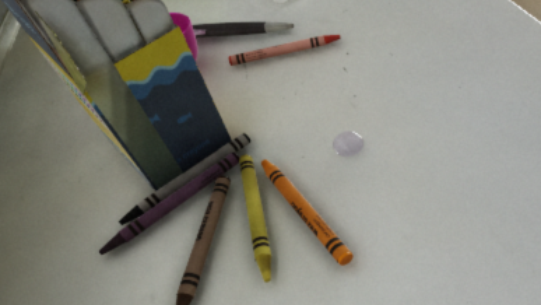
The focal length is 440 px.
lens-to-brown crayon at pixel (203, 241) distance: 238 mm
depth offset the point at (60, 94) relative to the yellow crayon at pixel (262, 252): 189 mm
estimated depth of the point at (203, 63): 392 mm
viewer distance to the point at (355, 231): 224 mm
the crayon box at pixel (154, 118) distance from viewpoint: 262 mm
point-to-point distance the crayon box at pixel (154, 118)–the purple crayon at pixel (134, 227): 62 mm
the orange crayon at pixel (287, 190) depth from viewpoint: 248 mm
